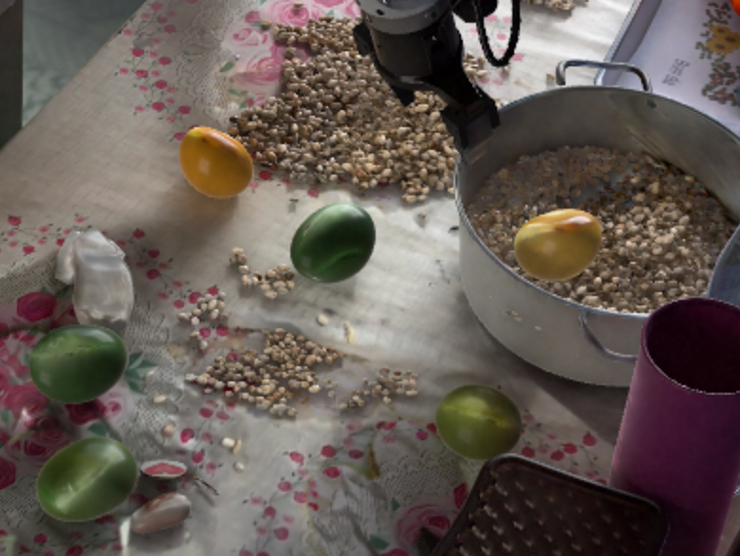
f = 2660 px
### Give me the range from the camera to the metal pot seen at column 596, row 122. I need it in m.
2.38 meters

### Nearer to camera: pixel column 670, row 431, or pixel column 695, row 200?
pixel column 670, row 431

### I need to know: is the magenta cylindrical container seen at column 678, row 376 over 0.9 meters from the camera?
yes

